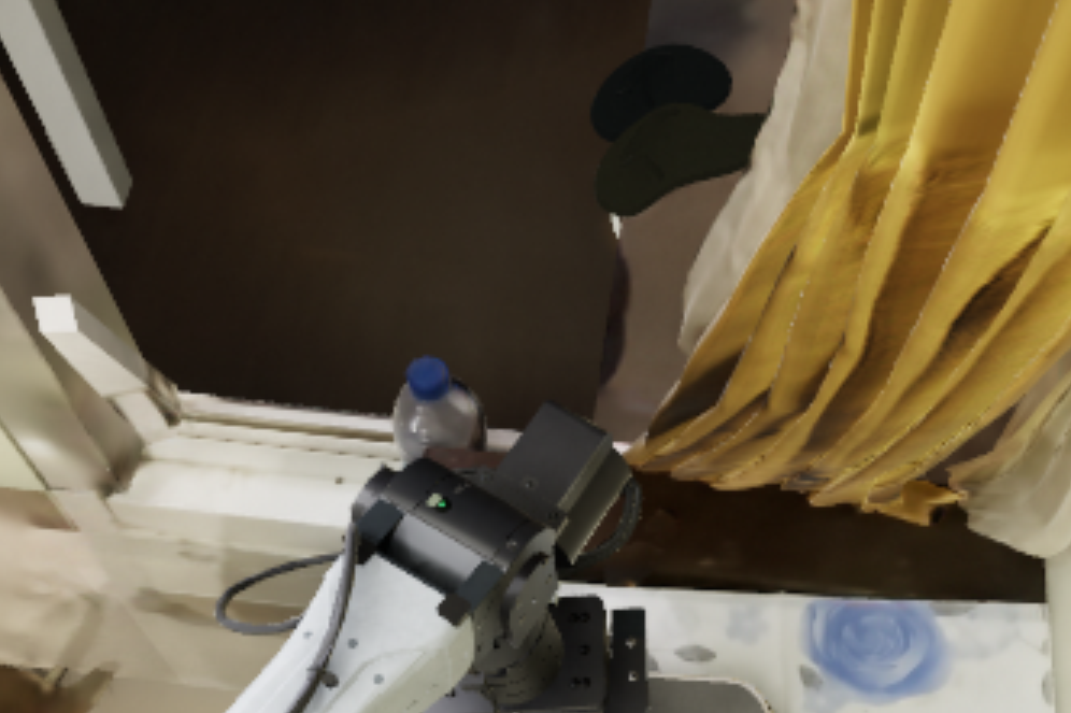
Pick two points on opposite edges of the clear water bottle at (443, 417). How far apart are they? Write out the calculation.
True size ≈ 7.7 cm
Edge pixels: (393, 429), (483, 409)
Apparent size = sqrt((483 - 393)^2 + (429 - 409)^2) = 92 px
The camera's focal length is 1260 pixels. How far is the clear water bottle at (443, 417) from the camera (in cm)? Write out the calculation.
Depth = focal length * true size / apparent size = 1260 * 7.7 / 92 = 105.5 cm
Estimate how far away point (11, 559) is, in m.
1.39
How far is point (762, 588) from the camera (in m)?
1.00
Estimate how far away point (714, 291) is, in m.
0.89
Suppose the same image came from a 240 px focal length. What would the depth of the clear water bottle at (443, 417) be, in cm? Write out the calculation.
Depth = focal length * true size / apparent size = 240 * 7.7 / 92 = 20.1 cm
